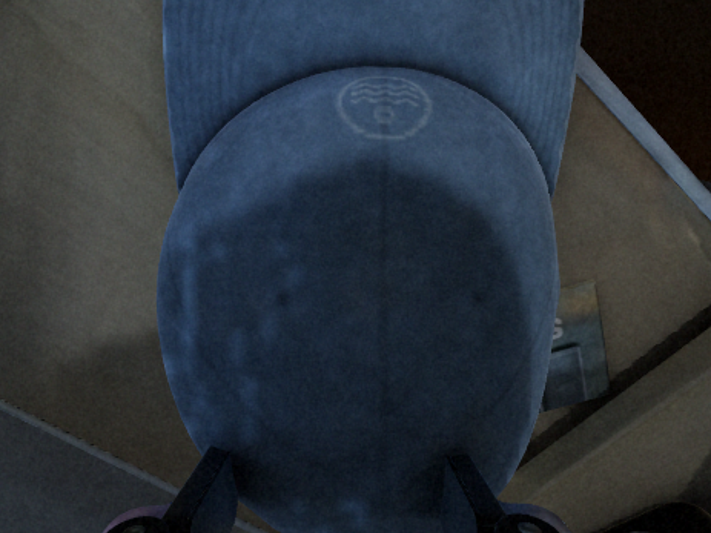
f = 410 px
the point at [630, 163] camera depth = 20 centimetres
far object the point at [5, 125] vs the point at [330, 331] = the point at [5, 125]
distance from camera to the light blue cap at [383, 126] = 11 centimetres
the point at [386, 409] range from camera = 10 centimetres
the point at [501, 440] range from camera = 12 centimetres
the point at [206, 436]–the light blue cap at [383, 126] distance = 10 centimetres
